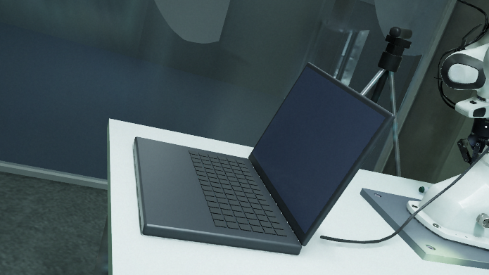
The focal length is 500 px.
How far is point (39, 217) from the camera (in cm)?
190.5
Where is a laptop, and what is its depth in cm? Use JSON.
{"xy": [288, 164], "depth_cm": 85.0}
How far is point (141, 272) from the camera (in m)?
0.575
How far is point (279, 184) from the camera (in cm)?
84.6
